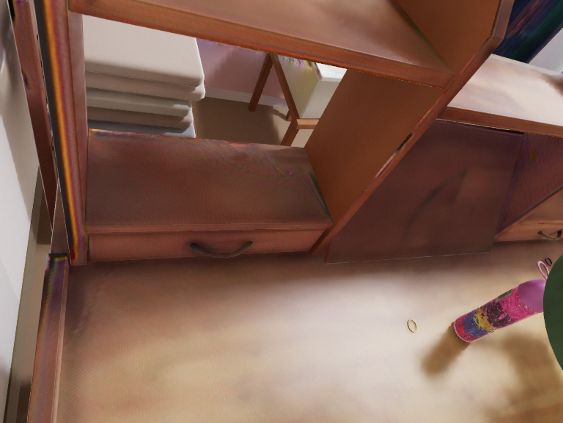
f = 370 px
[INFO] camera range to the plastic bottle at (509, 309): 0.446 m
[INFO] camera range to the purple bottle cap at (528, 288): 0.427 m
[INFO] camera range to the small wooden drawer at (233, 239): 0.428 m
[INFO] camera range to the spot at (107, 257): 0.392 m
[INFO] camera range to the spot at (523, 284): 0.437 m
